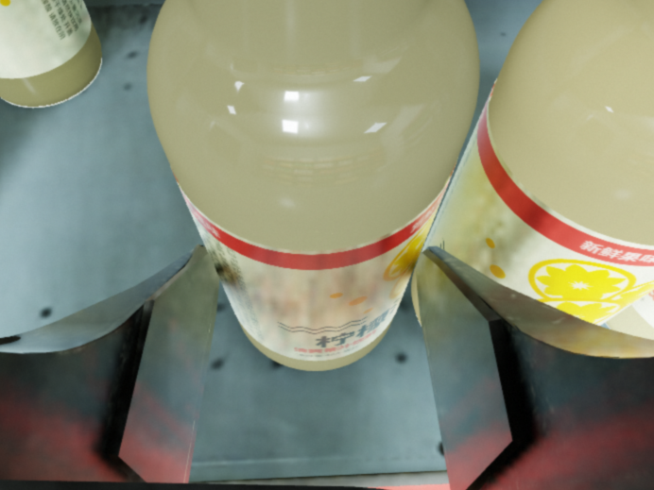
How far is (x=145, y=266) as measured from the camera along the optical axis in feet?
0.74

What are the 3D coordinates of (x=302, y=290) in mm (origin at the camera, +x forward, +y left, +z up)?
(117, 6, -11)

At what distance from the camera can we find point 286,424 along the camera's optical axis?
19.4 cm

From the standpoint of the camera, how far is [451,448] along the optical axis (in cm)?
11.6

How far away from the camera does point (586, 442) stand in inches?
2.50

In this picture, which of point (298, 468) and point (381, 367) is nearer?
point (298, 468)

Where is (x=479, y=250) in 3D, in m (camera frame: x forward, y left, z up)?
(0.145, -0.042, -0.002)

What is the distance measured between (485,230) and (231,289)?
7.0 centimetres

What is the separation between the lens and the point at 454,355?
0.11 meters

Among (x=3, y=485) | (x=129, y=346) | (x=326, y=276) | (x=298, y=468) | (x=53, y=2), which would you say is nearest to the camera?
(x=3, y=485)

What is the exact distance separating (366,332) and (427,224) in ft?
0.18

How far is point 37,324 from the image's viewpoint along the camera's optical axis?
20.9cm

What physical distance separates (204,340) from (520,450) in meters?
0.08

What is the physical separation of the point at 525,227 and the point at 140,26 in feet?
0.87

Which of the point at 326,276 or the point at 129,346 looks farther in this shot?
the point at 326,276

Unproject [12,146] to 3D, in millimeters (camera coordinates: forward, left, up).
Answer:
(254, 162, 50)

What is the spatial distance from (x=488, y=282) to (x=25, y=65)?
239mm

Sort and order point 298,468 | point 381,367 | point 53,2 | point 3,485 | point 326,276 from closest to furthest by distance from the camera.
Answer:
point 3,485, point 326,276, point 298,468, point 381,367, point 53,2

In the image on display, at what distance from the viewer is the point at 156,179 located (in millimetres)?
248

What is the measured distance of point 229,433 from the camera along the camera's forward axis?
0.19 meters

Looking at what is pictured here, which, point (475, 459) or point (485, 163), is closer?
point (475, 459)

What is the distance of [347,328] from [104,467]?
81mm

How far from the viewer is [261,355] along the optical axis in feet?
0.68
